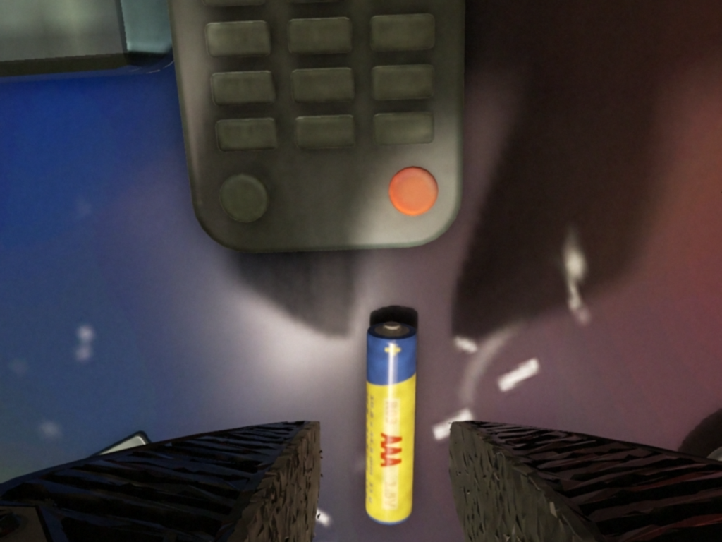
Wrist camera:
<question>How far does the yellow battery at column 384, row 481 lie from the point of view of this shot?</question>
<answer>approximately 13.2 centimetres</answer>
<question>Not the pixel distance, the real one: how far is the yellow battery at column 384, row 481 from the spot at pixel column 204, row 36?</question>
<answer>approximately 9.3 centimetres</answer>
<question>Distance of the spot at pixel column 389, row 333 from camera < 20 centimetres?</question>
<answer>yes</answer>
